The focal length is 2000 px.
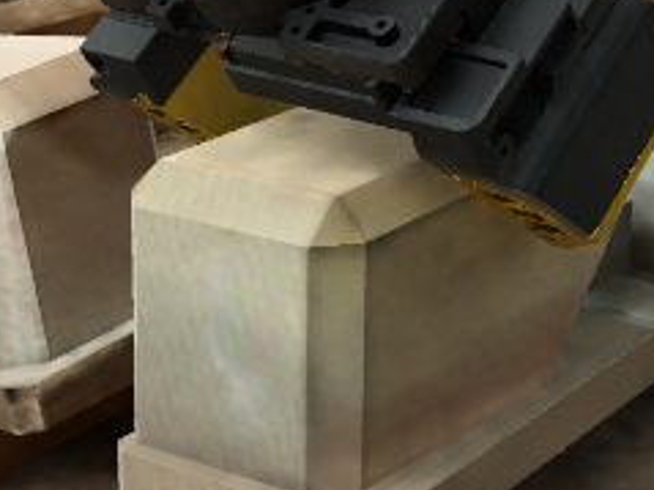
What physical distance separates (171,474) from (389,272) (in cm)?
7.5

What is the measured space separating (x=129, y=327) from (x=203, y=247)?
10.2 cm

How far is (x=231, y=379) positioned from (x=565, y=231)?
0.09m

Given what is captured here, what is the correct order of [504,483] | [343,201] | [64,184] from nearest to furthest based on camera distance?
[343,201] → [504,483] → [64,184]

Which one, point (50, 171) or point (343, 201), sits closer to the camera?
point (343, 201)

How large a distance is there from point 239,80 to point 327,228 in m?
0.04

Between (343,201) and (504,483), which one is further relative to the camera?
(504,483)

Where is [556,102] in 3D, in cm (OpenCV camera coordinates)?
(5.2, -3.2, 44.9)

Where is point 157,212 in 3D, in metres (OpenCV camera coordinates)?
(-0.040, -0.008, 0.477)

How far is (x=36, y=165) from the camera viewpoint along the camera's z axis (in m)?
0.54

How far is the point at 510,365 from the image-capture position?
51.9cm

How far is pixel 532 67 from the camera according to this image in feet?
1.43

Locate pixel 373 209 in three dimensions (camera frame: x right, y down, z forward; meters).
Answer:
(0.011, -0.008, 0.463)

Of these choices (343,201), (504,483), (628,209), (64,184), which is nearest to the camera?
(343,201)

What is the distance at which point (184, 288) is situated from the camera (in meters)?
0.48

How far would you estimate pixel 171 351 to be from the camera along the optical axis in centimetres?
48.7

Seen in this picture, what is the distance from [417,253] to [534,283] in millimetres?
57

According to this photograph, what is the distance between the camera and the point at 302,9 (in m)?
0.45

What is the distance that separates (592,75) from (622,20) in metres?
0.02

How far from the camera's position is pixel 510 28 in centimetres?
44.5

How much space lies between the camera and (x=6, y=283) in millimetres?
545

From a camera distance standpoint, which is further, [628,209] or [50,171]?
[628,209]

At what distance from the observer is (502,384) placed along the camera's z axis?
51.8 cm
